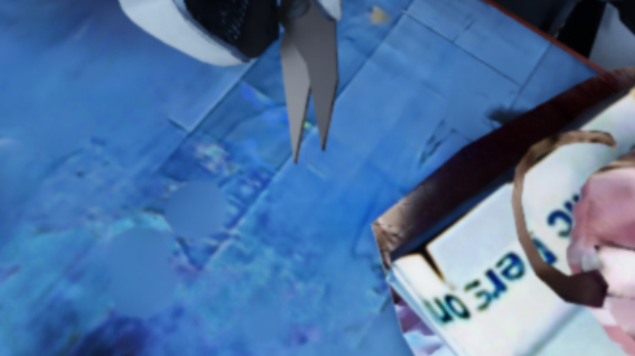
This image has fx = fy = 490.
depth offset point <491, 164> relative to the blue handled scissors near <318, 70> (centimetres): 17.2
farthest of point <559, 196> and point <270, 8>: point <559, 196>
point <371, 333> depth estimate (centimetres): 28.9
distance between point <371, 333> and the blue handled scissors near <318, 70> (centimetres): 19.0
Euclidean point <178, 277>–point <270, 8> (centimetres): 18.5
farther item, point <484, 55> vs point <145, 233>: point <484, 55>
point <178, 277> range from camera (centimetres): 29.6
